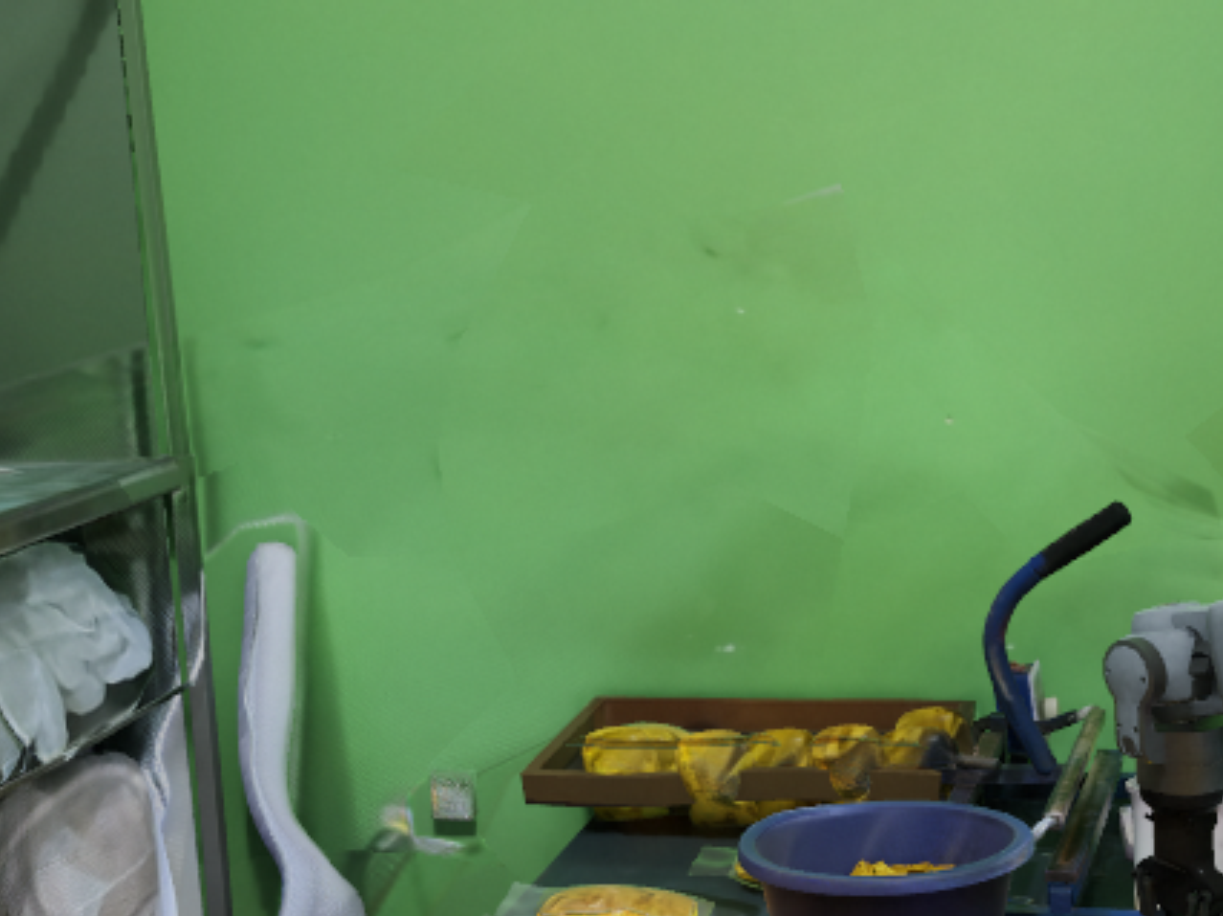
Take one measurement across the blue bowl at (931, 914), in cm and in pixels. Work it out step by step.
Real size: about 21.1 cm
Opposite edges: (767, 908), (1004, 908)
Size in the image = 1004 - 767 = 237 px
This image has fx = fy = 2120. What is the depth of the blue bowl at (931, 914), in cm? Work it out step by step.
Depth = focal length * real size / size in the image = 2120 * 21.1 / 237 = 188.7 cm
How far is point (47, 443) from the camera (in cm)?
297.0
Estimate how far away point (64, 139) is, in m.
2.88
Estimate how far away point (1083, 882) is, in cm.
219.6
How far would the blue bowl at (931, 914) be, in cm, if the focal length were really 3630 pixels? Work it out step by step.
Depth = focal length * real size / size in the image = 3630 * 21.1 / 237 = 323.2 cm
